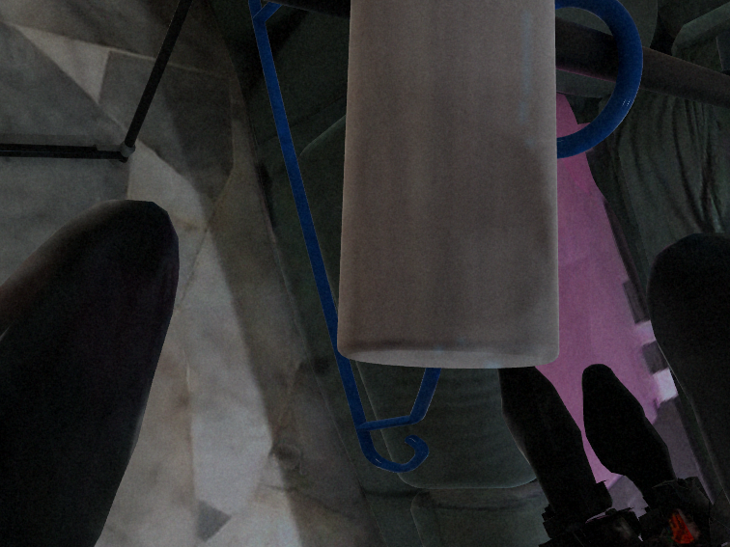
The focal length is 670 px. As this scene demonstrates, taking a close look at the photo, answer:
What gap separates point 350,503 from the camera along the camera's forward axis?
1152 mm

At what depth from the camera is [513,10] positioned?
11.5 centimetres

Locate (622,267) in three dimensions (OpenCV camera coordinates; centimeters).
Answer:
(41.3, -0.9, 107.7)

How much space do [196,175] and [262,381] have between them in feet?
1.19

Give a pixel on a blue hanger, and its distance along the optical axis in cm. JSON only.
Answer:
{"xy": [280, 123], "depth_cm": 36.7}

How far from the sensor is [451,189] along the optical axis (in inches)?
4.20

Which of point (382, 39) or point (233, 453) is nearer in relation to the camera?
point (382, 39)

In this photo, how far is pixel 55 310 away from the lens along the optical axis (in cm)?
6.7

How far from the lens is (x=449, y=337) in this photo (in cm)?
10.2

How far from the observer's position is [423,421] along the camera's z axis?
2.942ft

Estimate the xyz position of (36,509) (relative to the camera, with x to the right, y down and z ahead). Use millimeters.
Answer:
(-32, 23, 64)

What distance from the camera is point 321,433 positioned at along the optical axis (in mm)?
1153

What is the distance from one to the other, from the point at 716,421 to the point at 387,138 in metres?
0.06

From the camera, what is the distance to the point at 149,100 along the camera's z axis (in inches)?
37.33

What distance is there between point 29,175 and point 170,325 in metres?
0.29

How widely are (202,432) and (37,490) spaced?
3.256ft

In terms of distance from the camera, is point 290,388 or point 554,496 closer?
point 554,496

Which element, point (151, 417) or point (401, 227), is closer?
point (401, 227)
